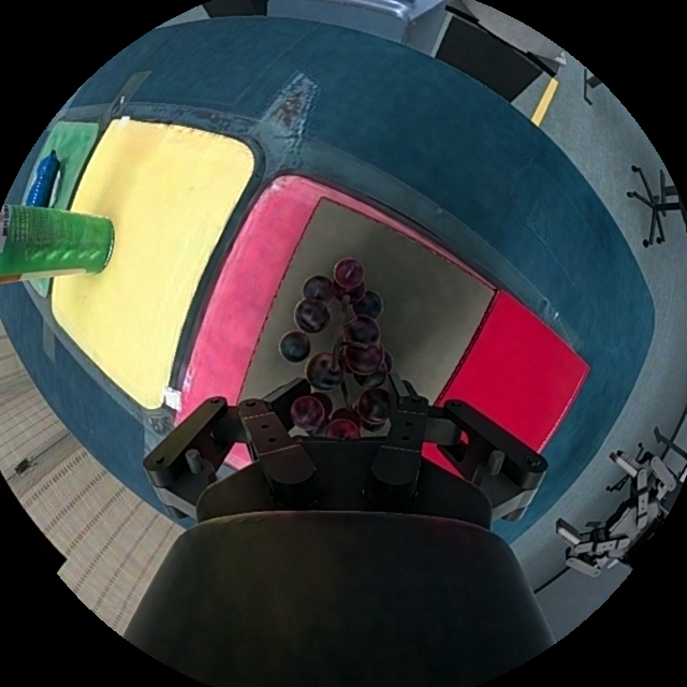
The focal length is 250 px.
Depth to the mat located at (159, 176), please.
(A) 43 mm (B) 83 mm (C) 159 mm (D) 306 mm
=> (C)
How far back from the lens is the surface at (98, 334)?
(A) 359 mm (B) 198 mm (C) 110 mm (D) 61 mm
=> (B)
Is the green chip can located at (91, 250) less than 89 mm out from the lens?
(A) Yes (B) No
=> (B)
